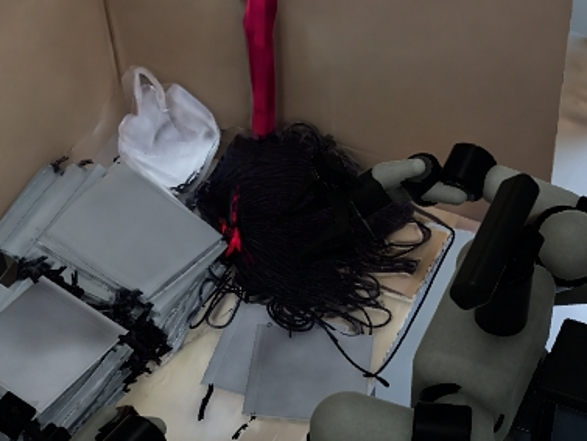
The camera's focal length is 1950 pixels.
Operator: what is distance of the white bag @ (175, 156) to the camera
Robot: 292 cm
Operator: What's the distance to point (231, 326) from the camera position?
Robot: 280 cm
Operator: Check the photo: how much farther is the grey pouch @ (299, 379) than point (125, 415)?
Robot: 53 cm
Operator: What depth would a depth sensor at the camera report for point (109, 416)?
Robot: 220 cm
Operator: Depth check: which is nearer the camera, point (481, 324) or point (170, 320)?
Robot: point (481, 324)
Operator: Compute the depth of point (340, 165) in camera coordinates.
Robot: 257 cm
Operator: Please tell me the depth of point (422, 371) as seen from the camera.
Robot: 213 cm
Operator: Point (340, 165) is how far from the grey pouch @ (299, 379)?
Robot: 34 cm
